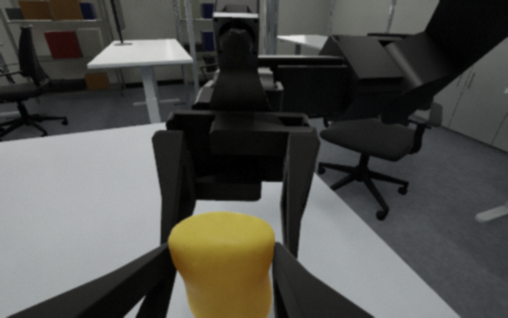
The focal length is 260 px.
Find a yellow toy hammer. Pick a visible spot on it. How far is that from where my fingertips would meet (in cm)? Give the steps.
Where the fingertips would meet: at (224, 255), depth: about 10.8 cm
Yellow toy hammer: at (204, 246), depth: about 9.0 cm
Forward = object depth - fingertip depth = 9.0 - 10.8 = -1.8 cm
Right of the fingertips: about -0.5 cm
Down from the fingertips: about -0.9 cm
Distance = sqrt(forward^2 + right^2 + down^2) = sqrt((-1.8)^2 + (-0.5)^2 + (-0.9)^2) = 2.1 cm
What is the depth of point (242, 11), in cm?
13.8
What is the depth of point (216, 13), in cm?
13.6
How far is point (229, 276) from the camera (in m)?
0.092
